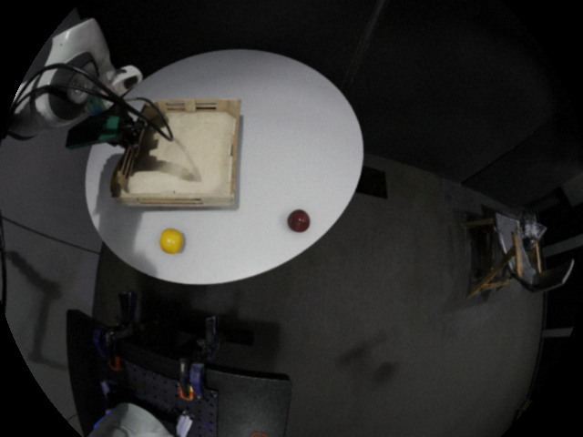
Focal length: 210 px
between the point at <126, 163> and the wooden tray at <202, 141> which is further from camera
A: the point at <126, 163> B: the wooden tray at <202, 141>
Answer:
B
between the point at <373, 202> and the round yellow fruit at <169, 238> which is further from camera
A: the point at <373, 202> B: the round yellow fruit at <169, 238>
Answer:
A
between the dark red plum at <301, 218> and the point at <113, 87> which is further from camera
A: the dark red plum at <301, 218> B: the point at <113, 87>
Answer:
A
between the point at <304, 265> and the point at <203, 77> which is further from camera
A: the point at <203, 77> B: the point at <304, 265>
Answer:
B
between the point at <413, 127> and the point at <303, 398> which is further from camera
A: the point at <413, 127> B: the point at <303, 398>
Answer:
A
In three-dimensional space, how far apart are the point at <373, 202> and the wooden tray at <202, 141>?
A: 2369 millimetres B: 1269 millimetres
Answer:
B
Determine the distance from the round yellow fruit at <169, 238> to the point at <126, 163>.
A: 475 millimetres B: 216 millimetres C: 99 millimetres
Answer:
B
